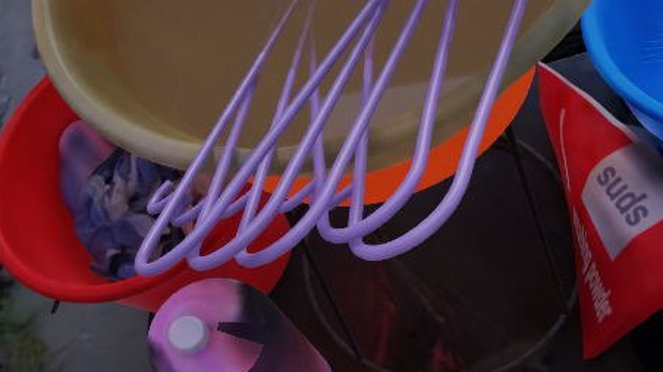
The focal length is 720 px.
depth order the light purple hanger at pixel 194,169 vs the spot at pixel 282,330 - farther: The spot at pixel 282,330
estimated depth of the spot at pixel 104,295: 69.8 cm
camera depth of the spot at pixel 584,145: 84.6 cm
